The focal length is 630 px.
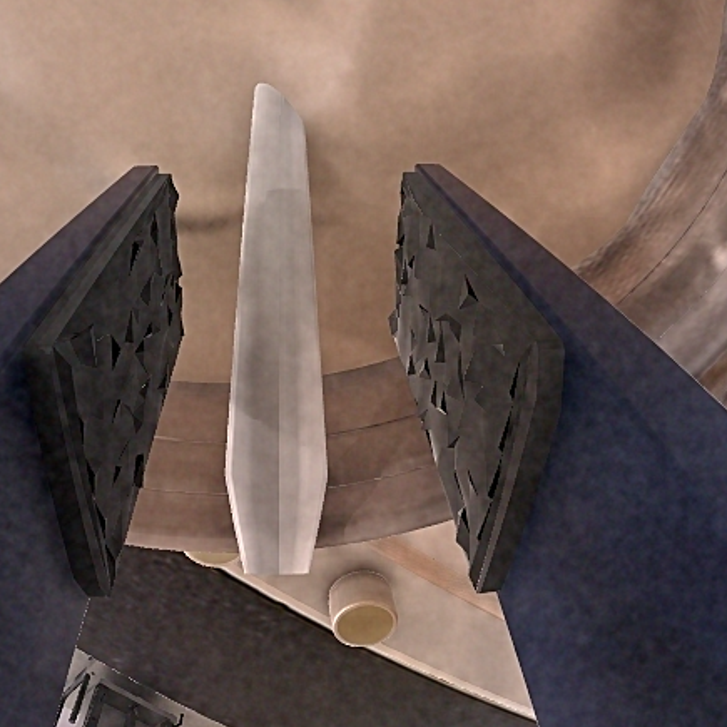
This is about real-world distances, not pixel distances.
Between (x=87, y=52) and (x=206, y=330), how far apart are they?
0.200 ft

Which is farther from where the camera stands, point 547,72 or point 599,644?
point 547,72

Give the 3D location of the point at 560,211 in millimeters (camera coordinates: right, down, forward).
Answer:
(39, -28, 117)

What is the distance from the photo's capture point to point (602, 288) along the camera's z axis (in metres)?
0.119

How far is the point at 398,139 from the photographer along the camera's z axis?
109 millimetres

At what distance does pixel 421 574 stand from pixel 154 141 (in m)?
0.304

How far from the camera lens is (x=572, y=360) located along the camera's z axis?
0.040 meters

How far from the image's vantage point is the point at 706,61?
0.115m

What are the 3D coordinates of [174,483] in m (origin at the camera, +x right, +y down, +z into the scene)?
(-0.030, 0.020, 0.100)

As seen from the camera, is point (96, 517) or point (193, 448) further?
point (193, 448)

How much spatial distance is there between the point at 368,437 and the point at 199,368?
3.9 centimetres

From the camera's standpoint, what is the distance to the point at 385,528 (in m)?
0.094

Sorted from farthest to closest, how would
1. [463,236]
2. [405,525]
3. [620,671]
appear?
[405,525] → [463,236] → [620,671]

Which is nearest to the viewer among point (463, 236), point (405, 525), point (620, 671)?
point (620, 671)

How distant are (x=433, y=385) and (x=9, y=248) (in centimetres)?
9.5

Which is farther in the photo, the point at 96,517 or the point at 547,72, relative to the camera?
the point at 547,72

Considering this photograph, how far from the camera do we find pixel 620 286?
0.380 ft

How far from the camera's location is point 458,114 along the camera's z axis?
4.29 inches

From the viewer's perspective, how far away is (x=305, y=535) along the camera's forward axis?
0.088 m

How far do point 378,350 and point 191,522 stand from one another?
0.178ft

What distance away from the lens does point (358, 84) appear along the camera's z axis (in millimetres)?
105

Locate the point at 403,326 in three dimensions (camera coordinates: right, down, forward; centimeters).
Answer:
(0.5, -0.5, 8.5)
